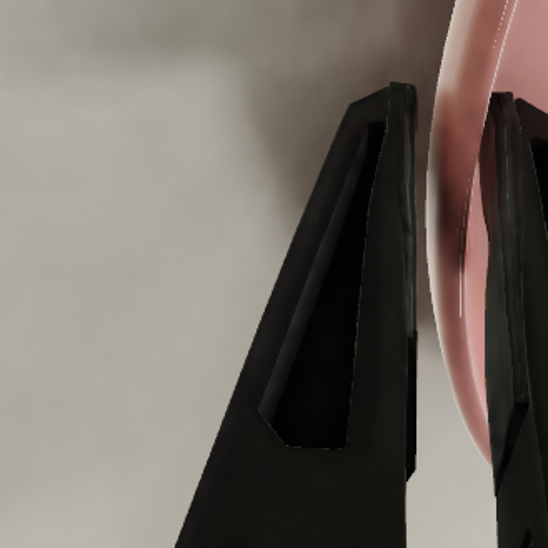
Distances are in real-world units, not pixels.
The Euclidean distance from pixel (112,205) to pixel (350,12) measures 3.8 cm.
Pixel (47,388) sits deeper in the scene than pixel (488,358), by 3.1 cm.
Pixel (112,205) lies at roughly 12.5 cm from the camera.
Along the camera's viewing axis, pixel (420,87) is 14.2 cm out.
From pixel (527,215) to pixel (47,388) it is 6.6 cm.
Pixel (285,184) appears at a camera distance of 13.7 cm.
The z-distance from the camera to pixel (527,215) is 9.9 cm.
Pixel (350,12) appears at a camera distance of 12.9 cm.
